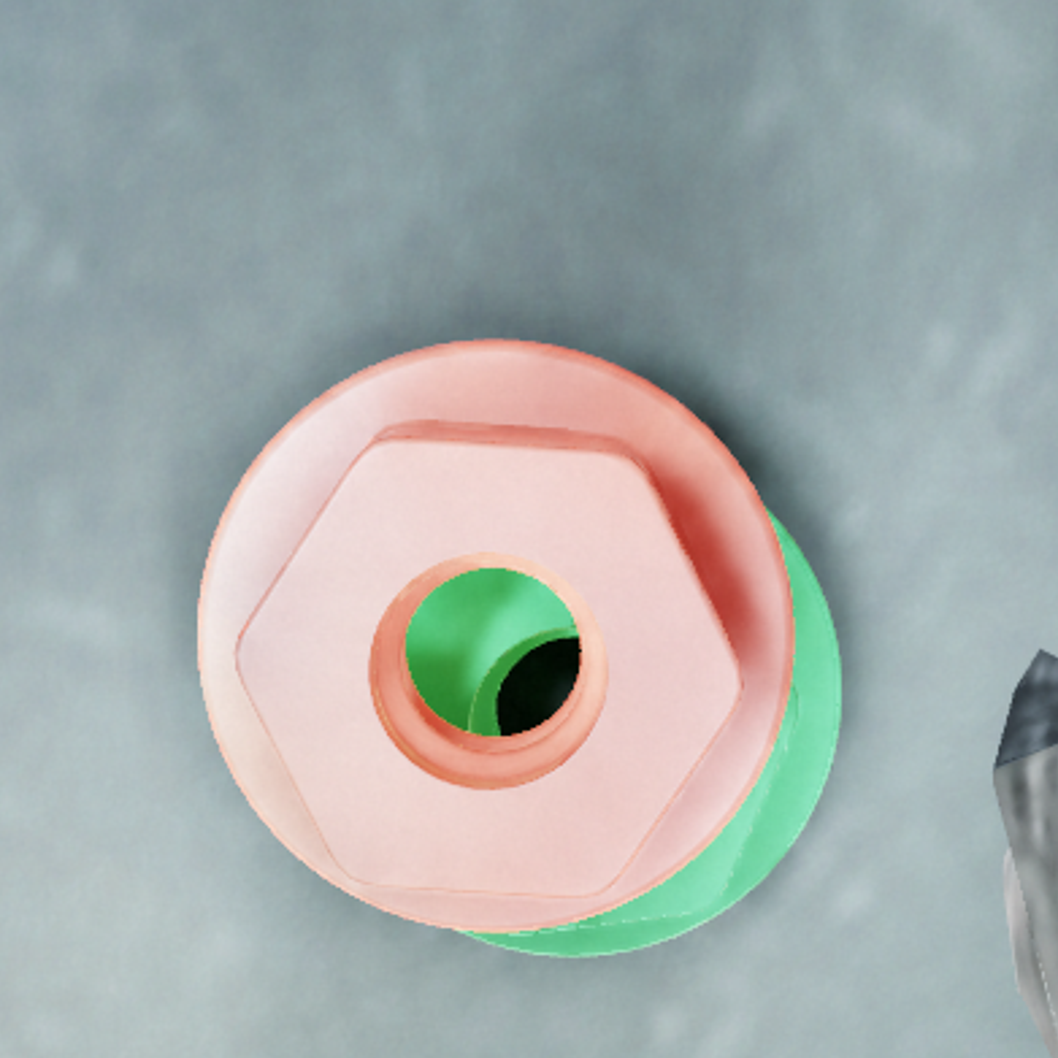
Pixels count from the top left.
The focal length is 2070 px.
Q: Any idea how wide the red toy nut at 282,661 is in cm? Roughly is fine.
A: 3
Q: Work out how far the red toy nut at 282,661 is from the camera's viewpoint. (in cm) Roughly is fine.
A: 11
